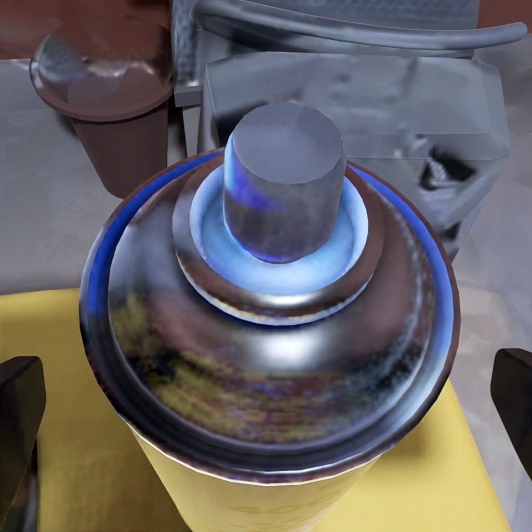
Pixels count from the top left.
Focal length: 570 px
is the gripper right of the spot at pixel x=410, y=500
Answer: no
Does the end effector have to travel left to line up with the spot at pixel x=396, y=523?
Answer: no
Still short of the spot at pixel x=396, y=523 after the jaws advance 41 mm straight ahead?
Answer: yes
How much left-right adjustment before the fingers are lined up with the spot at pixel x=33, y=467? Answer in millimeters.
Answer: My estimate is 90 mm to the left.
Robot self-check: advance 200 mm in gripper direction; still short of the spot at pixel x=410, y=500?
Answer: no
How far ahead of the fingertips is the spot at pixel x=33, y=467, measured along the gripper's pointing direction? Answer in millimeters.
Answer: 102 mm or so.
wrist camera vertical offset from the gripper axis to the spot at pixel x=396, y=523
Answer in millimeters.
Answer: The spot at pixel x=396, y=523 is 116 mm down.
In the end effector frame, what up/down move lines me up with the spot at pixel x=33, y=467? Answer in millimeters.
Answer: Move 95 mm down.
